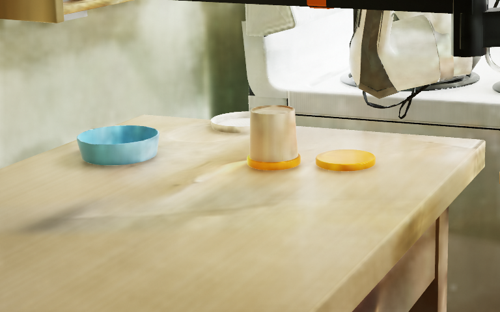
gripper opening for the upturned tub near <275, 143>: 57 millimeters
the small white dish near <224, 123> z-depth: 1379 millimeters
